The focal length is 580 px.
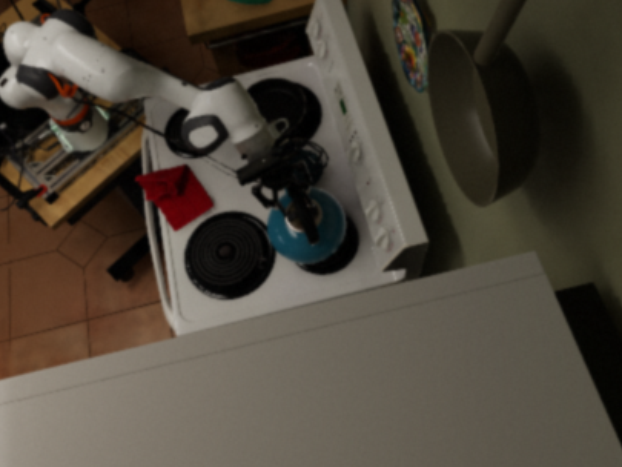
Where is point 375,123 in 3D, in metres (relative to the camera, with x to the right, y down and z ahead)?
(0.153, -0.262, 1.367)

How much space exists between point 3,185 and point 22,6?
815mm

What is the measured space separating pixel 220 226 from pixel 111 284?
1.17 meters

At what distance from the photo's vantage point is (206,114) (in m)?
1.21

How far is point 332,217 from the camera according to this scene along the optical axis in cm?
142.8

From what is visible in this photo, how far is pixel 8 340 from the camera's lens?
8.042ft

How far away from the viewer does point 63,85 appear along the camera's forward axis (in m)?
1.28

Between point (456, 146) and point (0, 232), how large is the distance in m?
2.47

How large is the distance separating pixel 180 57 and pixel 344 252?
1917mm

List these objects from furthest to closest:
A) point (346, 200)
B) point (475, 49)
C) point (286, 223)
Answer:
1. point (346, 200)
2. point (286, 223)
3. point (475, 49)

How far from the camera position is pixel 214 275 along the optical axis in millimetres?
1535

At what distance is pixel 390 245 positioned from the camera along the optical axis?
1.31 m

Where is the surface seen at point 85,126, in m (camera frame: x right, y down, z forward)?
(-0.707, -0.334, 1.754)

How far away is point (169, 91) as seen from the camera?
130.6 cm

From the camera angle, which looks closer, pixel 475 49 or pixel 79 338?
pixel 475 49

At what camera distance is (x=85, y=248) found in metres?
2.59

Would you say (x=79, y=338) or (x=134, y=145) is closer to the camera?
(x=134, y=145)
